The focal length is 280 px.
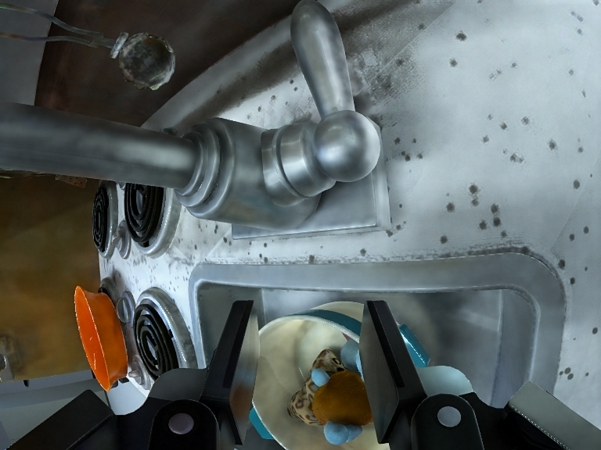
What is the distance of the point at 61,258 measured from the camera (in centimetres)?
36.8

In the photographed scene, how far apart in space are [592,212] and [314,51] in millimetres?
128

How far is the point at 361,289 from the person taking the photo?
0.425 ft

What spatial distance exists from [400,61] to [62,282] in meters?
0.566

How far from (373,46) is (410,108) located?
0.045 m

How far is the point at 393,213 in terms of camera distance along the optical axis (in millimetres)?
124

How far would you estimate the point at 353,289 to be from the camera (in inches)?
5.20

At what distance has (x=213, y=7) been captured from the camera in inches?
5.92

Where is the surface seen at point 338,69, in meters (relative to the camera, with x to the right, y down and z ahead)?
(0.013, -0.054, 0.085)

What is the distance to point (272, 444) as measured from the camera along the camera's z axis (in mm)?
195

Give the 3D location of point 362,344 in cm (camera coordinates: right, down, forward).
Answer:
(1.9, 3.7, 7.9)

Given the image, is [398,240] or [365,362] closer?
[365,362]

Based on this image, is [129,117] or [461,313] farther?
[129,117]

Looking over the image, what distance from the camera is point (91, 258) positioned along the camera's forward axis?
1.374 ft

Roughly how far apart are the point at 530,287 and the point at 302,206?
10.3 centimetres

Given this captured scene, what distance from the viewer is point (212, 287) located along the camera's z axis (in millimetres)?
221

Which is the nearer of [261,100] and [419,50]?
[419,50]
